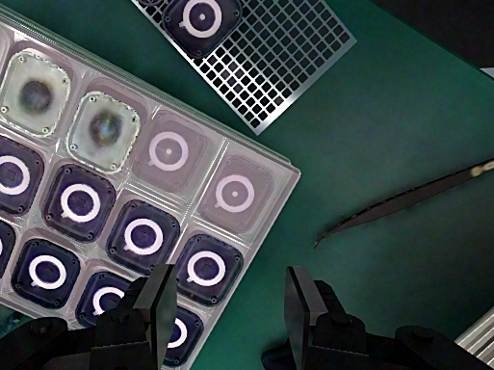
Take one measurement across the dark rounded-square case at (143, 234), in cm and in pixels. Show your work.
Actual size ~ 4.2 cm
Opposite edges: (128, 268), (156, 208)
Apparent size = sqrt((156 - 128)**2 + (268 - 208)**2) = 66 px
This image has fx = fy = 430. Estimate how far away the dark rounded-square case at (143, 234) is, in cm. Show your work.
Depth = focal length * actual size / apparent size = 430 * 4.2 / 66 = 27.4 cm
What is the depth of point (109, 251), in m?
0.26
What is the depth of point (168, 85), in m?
0.28
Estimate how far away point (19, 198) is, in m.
0.26
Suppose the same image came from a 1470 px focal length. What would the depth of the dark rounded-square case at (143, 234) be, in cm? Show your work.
Depth = focal length * actual size / apparent size = 1470 * 4.2 / 66 = 93.5 cm
